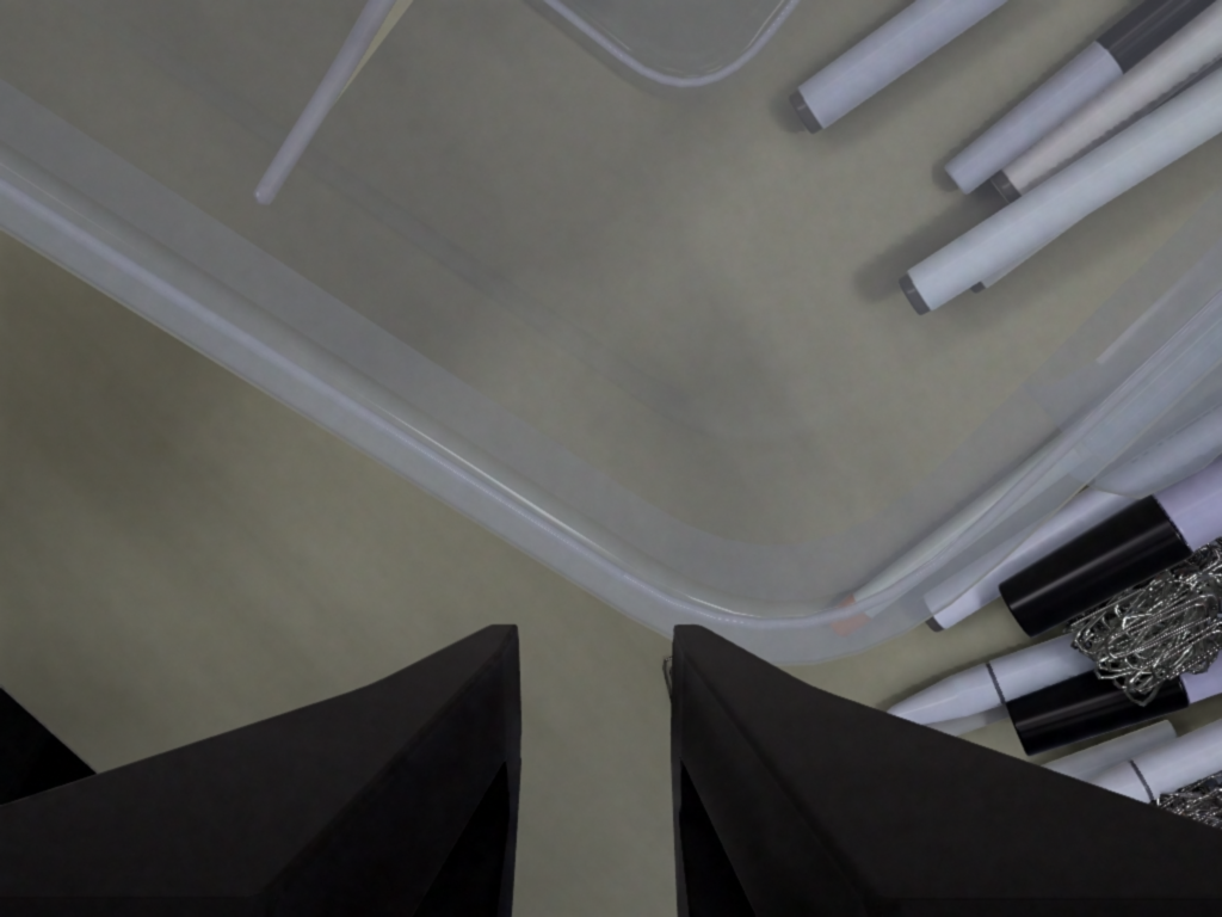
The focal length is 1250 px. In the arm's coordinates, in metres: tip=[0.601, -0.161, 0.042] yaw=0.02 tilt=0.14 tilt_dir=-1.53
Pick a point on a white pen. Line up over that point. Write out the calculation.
White pen: at (1201, 748)
Going straight down, the gripper lands at: (597, 542)
Gap right in the picture ≈ 0.165 m
Gap up in the picture ≈ -0.157 m
Picture right, in the arm's axes = (cos(yaw), sin(yaw)) = (cos(0.02), sin(0.02)) = (1.000, 0.020)
Picture up, in the arm's axes = (-sin(yaw), cos(yaw)) = (-0.020, 1.000)
Move = gap right × picture right + gap up × picture up = 0.165 × (1.000, 0.020) + (-0.157) × (-0.020, 1.000) = (0.168, -0.154) m
New position = tip + move = (0.601, -0.161) + (0.168, -0.154) = (0.769, -0.315) m
Distance to move = √(0.168² + (-0.154)²) = 0.228 m
Lined up already (within 0.02 m)? 0.228 ≥ 0.02, so no
